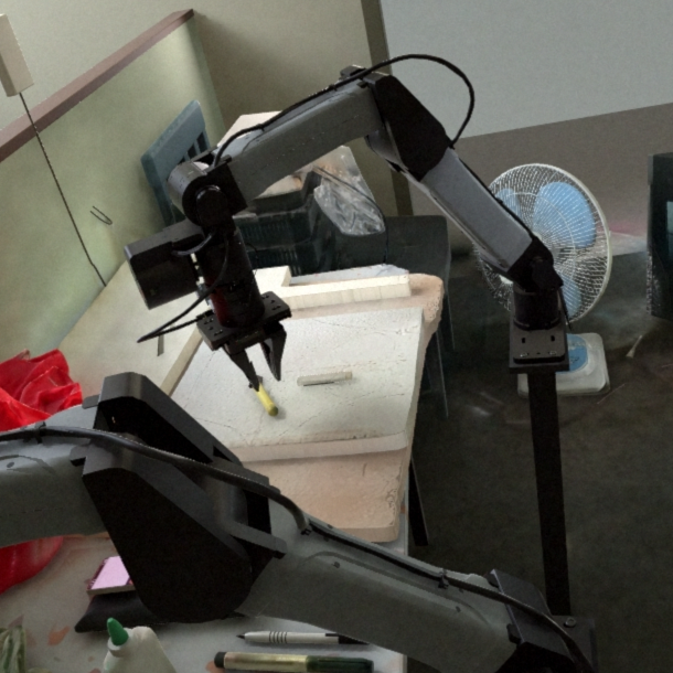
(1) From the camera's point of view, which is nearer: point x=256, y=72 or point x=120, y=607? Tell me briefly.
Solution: Point x=120, y=607 sits closer.
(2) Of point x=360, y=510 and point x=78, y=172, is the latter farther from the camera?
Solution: Yep.
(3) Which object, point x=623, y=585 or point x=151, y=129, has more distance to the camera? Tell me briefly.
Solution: Probably point x=151, y=129.
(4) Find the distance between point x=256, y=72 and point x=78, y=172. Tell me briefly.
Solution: It's about 1.05 meters.
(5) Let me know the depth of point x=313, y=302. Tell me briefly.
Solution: It's 1.28 meters away.
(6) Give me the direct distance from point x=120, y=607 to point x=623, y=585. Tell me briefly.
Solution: I get 1.07 meters.
